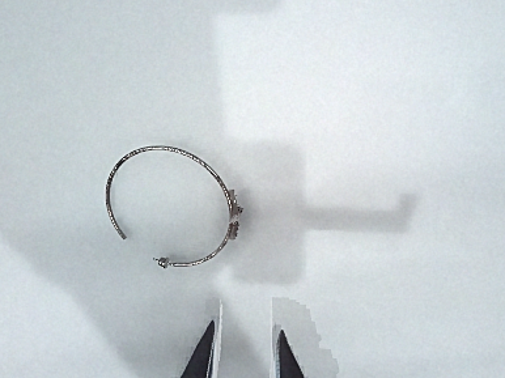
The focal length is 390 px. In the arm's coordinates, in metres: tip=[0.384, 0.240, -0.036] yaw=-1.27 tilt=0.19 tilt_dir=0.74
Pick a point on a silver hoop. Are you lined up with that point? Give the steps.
Silver hoop: at (229, 194)
Going straight down, the gripper lands at: (257, 245)
Gap right in the image ≈ -0.010 m
Gap up in the image ≈ 0.027 m
Image right, in the arm's axes = (cos(yaw), sin(yaw)) = (cos(-1.27), sin(-1.27)) = (0.296, -0.955)
Image up, in the arm's axes = (-sin(yaw), cos(yaw)) = (0.955, 0.296)
Move = gap right × image right + gap up × image up = -0.010 × (0.296, -0.955) + 0.027 × (0.955, 0.296) = (0.023, 0.018) m
New position = tip + move = (0.384, 0.240) + (0.023, 0.018) = (0.407, 0.258) m
Distance to move = √(0.023² + 0.018²) = 0.029 m
Lined up (within 0.02 m)? 0.029 ≥ 0.02, so no
